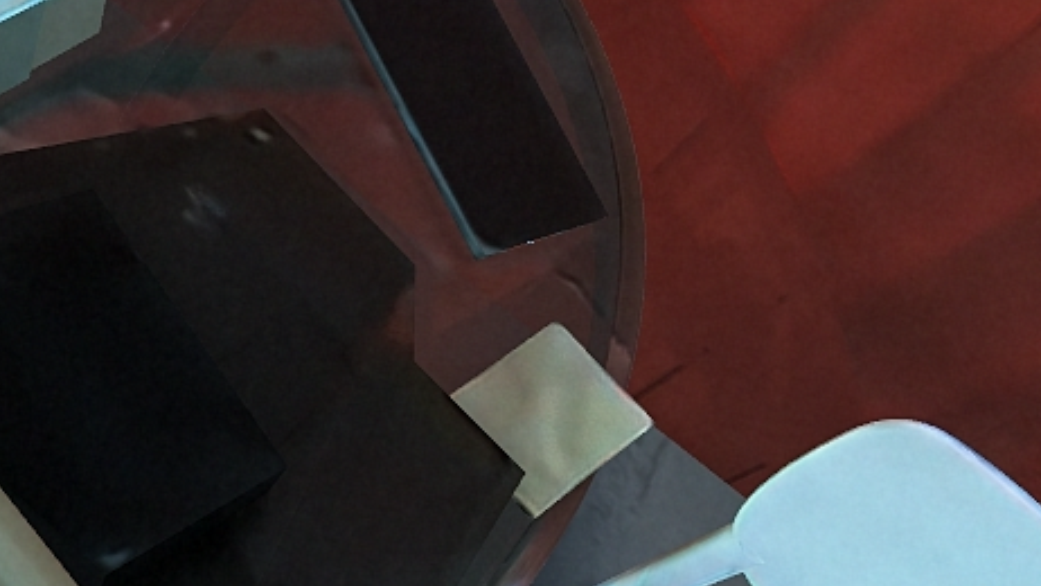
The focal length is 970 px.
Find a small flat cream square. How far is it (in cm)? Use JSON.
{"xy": [550, 422], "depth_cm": 40.4}
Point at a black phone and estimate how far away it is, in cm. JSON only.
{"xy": [537, 172], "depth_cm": 45.2}
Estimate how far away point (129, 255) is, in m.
0.304
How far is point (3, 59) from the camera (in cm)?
34.1
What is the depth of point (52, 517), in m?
0.266
